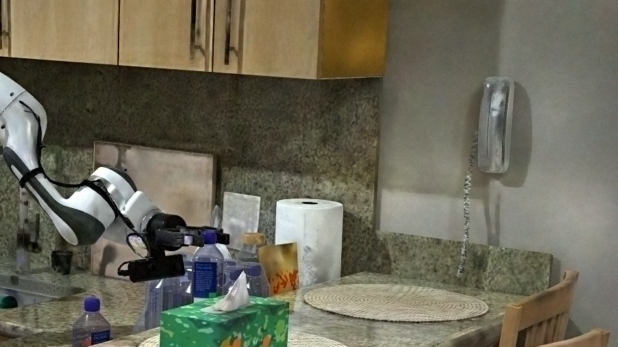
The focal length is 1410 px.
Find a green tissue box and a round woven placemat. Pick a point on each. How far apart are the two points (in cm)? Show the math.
Green tissue box: pixel (229, 342), depth ≈ 238.1 cm
Round woven placemat: pixel (376, 299), depth ≈ 305.9 cm
Difference in the image plane ≈ 30.6 cm
Depth difference = 305.9 - 238.1 = 67.8 cm
Straight-line distance = √(difference in the image plane² + depth difference²) = √(30.6² + 67.8²) = 74.4 cm
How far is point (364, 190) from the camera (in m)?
3.38
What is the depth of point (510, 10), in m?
3.14
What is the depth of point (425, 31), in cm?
325.5
